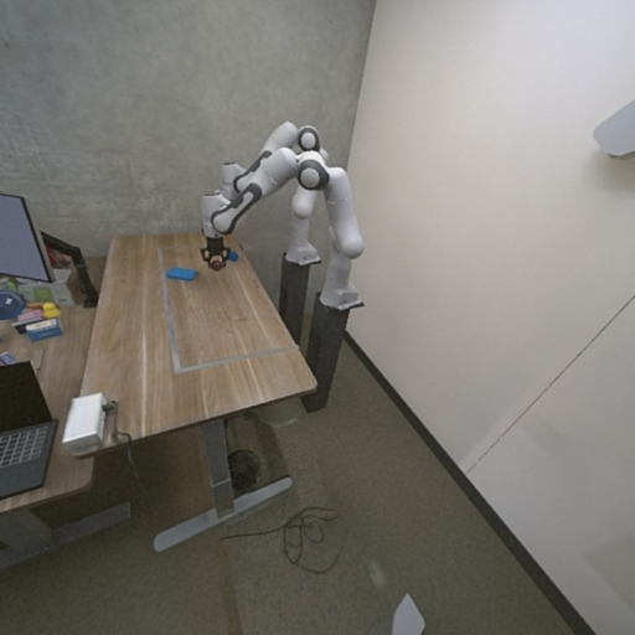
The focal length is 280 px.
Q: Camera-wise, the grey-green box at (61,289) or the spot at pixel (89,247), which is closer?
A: the grey-green box at (61,289)
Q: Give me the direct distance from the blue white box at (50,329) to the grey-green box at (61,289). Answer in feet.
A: 0.8 ft
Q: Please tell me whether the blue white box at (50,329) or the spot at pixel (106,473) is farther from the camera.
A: the spot at pixel (106,473)
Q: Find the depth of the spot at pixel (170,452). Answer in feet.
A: 5.3 ft
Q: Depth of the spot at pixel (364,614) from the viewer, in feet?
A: 3.9 ft
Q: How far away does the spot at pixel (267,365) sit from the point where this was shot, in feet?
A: 3.5 ft
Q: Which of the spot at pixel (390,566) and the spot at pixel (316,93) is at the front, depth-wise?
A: the spot at pixel (390,566)
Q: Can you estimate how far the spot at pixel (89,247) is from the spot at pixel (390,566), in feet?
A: 7.9 ft
